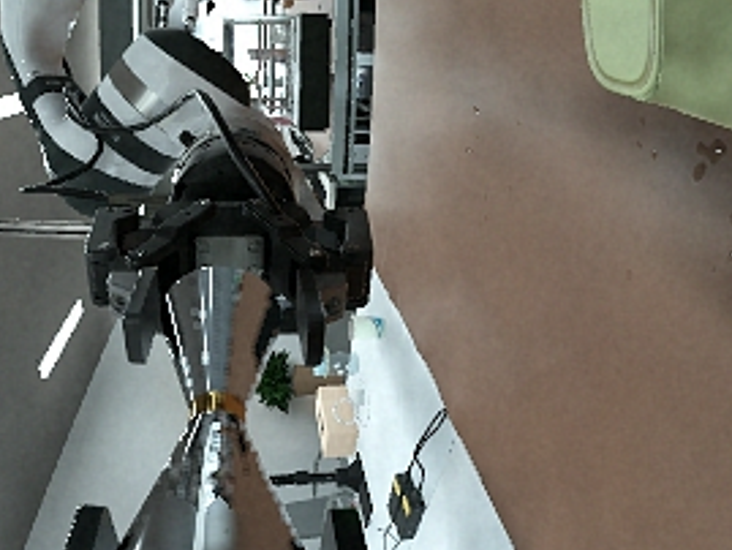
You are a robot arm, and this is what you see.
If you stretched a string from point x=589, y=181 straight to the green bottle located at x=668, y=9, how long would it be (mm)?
388 mm
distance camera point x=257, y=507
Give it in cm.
8.8 cm
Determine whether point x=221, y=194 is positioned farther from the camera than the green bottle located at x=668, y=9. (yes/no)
yes
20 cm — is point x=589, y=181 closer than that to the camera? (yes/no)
no
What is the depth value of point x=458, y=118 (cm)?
76.7 cm
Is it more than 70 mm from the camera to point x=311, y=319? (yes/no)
yes
